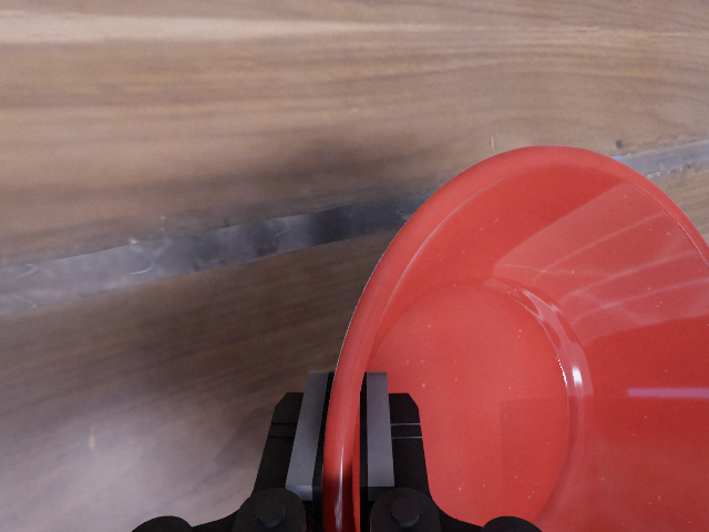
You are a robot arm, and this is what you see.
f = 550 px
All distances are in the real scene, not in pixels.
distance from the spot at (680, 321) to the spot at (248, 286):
173 millimetres
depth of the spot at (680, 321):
189 millimetres
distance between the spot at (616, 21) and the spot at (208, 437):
383 millimetres
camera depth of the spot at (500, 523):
95 millimetres
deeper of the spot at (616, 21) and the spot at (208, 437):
The spot at (616, 21)
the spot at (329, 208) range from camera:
274 millimetres
